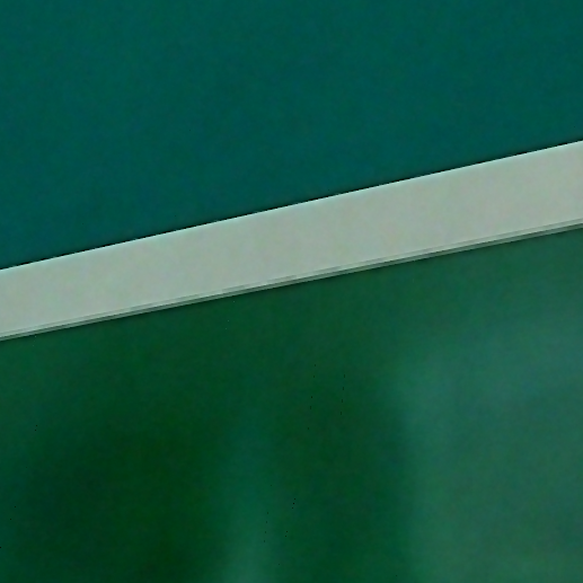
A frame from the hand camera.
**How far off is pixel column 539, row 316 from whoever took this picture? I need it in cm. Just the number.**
44.8

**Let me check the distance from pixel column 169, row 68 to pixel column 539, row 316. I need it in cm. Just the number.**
26.5

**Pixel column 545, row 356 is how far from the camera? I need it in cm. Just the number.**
43.6

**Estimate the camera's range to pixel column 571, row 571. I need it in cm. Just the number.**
38.4

